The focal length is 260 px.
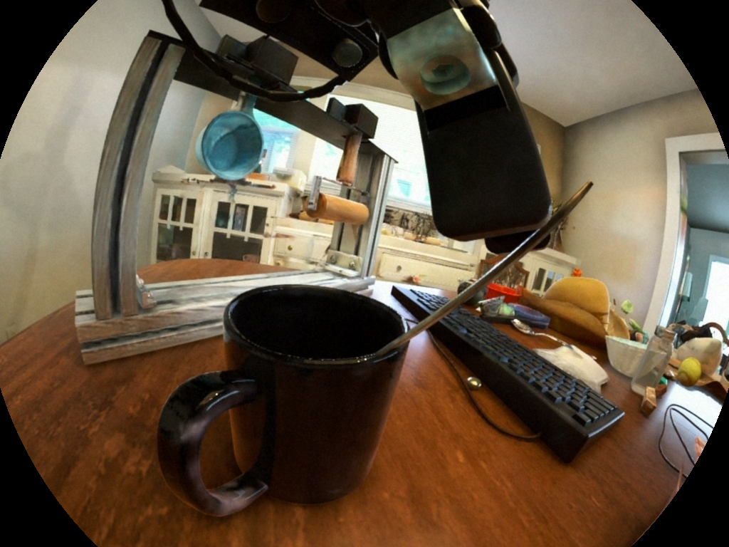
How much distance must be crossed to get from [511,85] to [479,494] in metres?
0.19

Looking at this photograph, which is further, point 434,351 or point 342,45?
point 434,351

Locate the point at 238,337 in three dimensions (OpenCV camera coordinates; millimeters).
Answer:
(-43, 22, 81)

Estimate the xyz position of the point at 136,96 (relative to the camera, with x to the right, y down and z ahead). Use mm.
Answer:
(-164, -127, 107)

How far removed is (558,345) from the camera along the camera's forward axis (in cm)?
40.2

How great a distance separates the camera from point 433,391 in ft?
0.74

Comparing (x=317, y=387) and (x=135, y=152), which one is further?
(x=135, y=152)

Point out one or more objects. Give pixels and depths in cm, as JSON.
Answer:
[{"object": "wide-brimmed hat", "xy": [588, 311], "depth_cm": 43.3}, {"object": "metal utensil", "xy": [492, 275], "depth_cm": 5.9}, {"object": "black keyboard", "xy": [510, 365], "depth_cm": 23.2}, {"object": "black mug", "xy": [275, 381], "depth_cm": 7.5}, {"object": "blue measuring cup", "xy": [221, 150], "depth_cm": 23.5}]

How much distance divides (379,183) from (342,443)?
404 mm

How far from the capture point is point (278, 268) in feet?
1.88

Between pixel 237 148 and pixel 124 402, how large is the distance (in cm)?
26.9

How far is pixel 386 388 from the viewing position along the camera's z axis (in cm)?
9.2

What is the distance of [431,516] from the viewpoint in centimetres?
9.6

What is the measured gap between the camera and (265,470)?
0.289 ft

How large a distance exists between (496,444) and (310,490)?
147 millimetres

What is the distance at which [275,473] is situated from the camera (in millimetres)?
87

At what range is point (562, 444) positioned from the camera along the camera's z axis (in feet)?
0.44

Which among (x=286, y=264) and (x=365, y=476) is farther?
(x=286, y=264)
